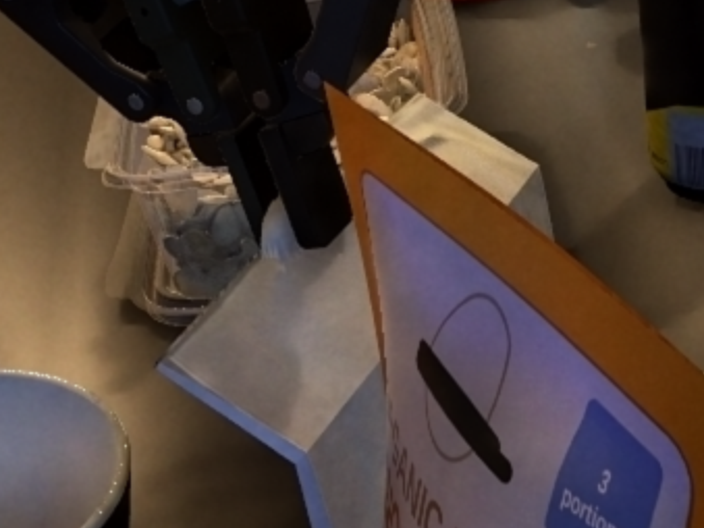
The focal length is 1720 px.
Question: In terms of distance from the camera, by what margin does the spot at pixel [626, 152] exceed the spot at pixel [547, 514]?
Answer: 46.1 cm

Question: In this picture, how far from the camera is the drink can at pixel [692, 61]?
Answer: 63.9 cm

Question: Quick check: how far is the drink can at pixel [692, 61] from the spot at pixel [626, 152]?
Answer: 8.8 cm

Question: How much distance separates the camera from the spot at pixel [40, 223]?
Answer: 74.2 cm

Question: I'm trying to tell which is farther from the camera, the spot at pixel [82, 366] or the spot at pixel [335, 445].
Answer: the spot at pixel [82, 366]

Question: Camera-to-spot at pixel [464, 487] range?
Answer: 28.0 cm

